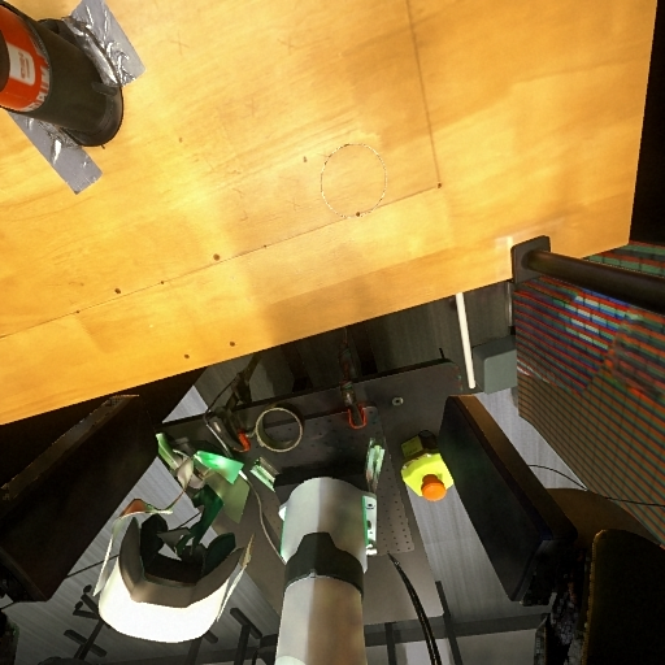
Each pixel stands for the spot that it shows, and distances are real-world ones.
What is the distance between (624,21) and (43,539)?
530mm

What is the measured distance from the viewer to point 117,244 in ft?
1.210

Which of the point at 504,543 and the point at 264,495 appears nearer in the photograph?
the point at 504,543

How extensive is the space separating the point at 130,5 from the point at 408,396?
589 millimetres

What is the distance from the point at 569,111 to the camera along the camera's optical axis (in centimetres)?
30.0

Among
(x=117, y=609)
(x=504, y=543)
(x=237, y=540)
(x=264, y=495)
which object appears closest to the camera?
(x=504, y=543)

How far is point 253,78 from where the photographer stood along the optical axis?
0.293 m

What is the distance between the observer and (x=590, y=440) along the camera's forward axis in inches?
36.31

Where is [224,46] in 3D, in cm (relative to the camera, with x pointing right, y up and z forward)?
(-11.1, 29.4, 28.3)

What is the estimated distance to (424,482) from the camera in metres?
0.464

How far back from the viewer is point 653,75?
0.377 m

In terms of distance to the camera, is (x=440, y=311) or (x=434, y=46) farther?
(x=440, y=311)

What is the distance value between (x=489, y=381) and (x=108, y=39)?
1.504 m

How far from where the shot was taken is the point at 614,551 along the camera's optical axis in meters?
0.037

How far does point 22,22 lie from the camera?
0.744 ft

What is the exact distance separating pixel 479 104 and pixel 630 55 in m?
0.149

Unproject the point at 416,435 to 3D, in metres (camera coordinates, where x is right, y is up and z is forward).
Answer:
(0.158, -0.195, 0.521)
